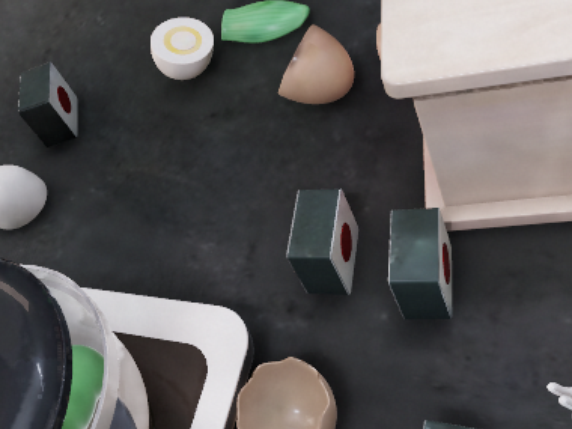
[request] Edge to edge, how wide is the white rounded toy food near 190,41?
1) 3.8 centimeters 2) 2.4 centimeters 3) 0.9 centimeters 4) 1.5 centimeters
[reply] 1
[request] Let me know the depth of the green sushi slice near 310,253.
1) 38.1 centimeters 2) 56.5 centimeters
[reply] 1
